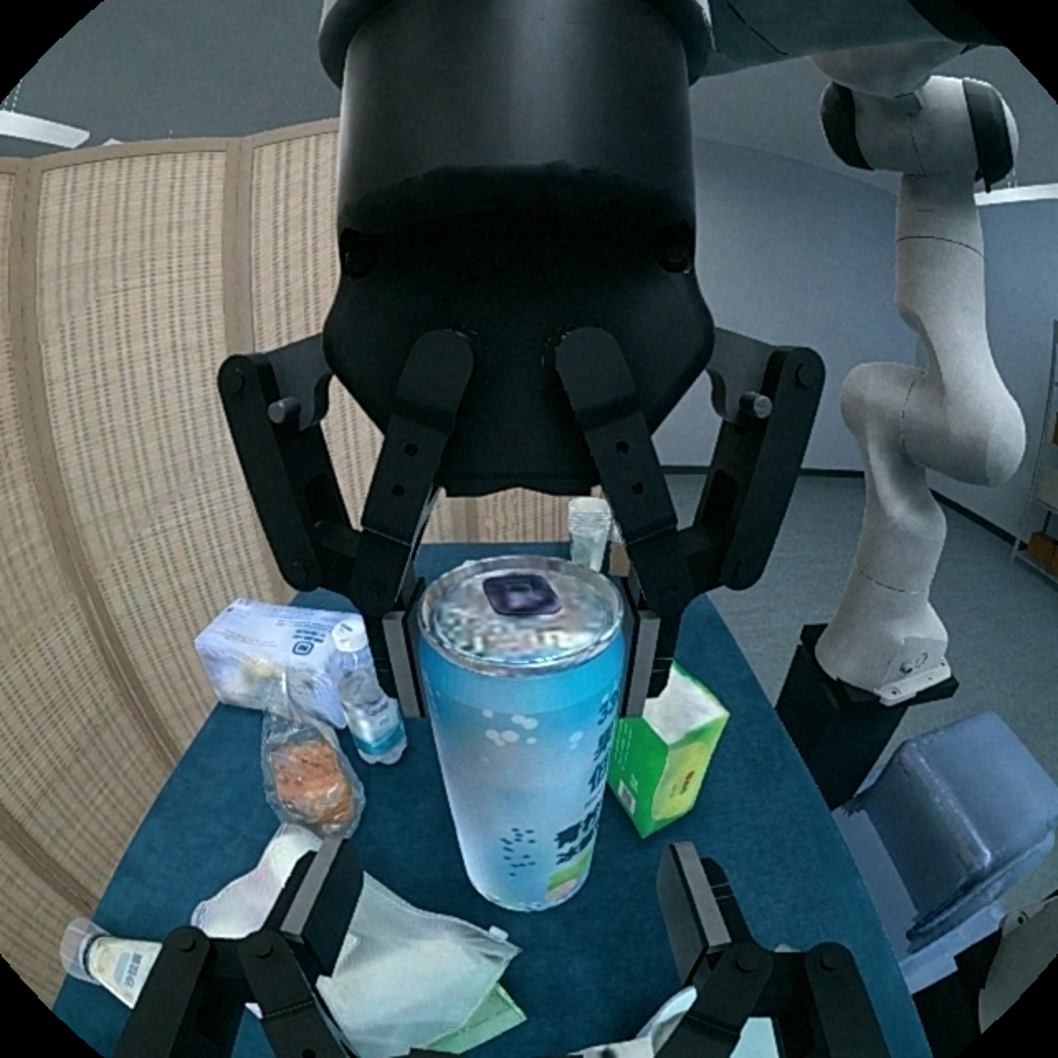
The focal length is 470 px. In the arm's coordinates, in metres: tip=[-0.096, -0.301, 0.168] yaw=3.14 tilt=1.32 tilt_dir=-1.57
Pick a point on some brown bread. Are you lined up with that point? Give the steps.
Brown bread: pixel (305, 774)
Going straight down, the gripper lands at: (527, 998)
Error right in the image ≈ -0.191 m
Error up in the image ≈ 0.160 m
Image right, in the arm's axes = (cos(yaw), sin(yaw)) = (cos(3.14), sin(3.14)) = (-1.000, 0.002)
Image up, in the arm's axes = (-sin(yaw), cos(yaw)) = (-0.002, -1.000)
Move = error right × image right + error up × image up = -0.191 × (-1.000, 0.002) + 0.160 × (-0.002, -1.000) = (0.191, -0.160) m
New position = tip + move = (-0.096, -0.301) + (0.191, -0.160) = (0.095, -0.461) m
Distance to move = √(0.191² + (-0.160)²) = 0.249 m
Lined up (within 0.02 m)? 0.249 ≥ 0.02, so no
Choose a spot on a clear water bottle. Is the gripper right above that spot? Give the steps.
Clear water bottle: pixel (371, 708)
Going straight down, the gripper lands at: (527, 998)
Error right in the image ≈ -0.141 m
Error up in the image ≈ 0.230 m
Image right, in the arm's axes = (cos(yaw), sin(yaw)) = (cos(3.14), sin(3.14)) = (-1.000, 0.002)
Image up, in the arm's axes = (-sin(yaw), cos(yaw)) = (-0.002, -1.000)
Move = error right × image right + error up × image up = -0.141 × (-1.000, 0.002) + 0.230 × (-0.002, -1.000) = (0.141, -0.230) m
New position = tip + move = (-0.096, -0.301) + (0.141, -0.230) = (0.045, -0.531) m
Distance to move = √(0.141² + (-0.230)²) = 0.270 m
Lined up (within 0.02 m)? 0.270 ≥ 0.02, so no
